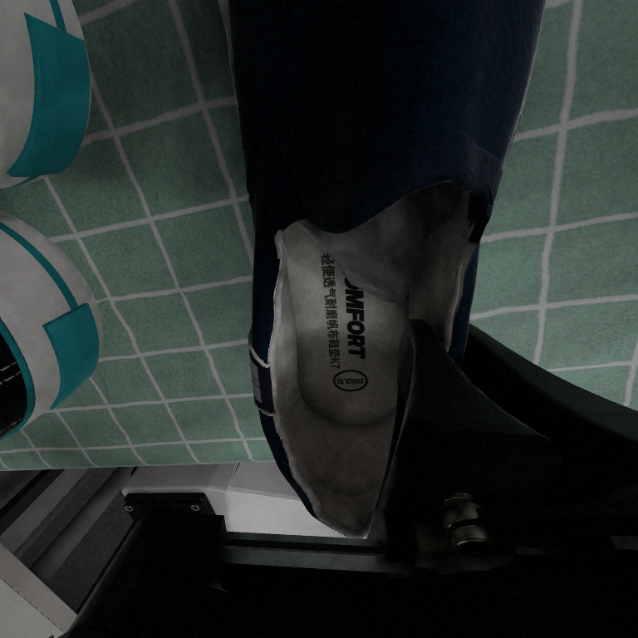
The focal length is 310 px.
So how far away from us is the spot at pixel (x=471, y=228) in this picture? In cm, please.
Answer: The camera is 7.9 centimetres from the spot at pixel (x=471, y=228).
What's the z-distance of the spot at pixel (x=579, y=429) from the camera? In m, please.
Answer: Roughly 0.061 metres.
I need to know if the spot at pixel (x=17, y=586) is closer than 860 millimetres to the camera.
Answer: yes
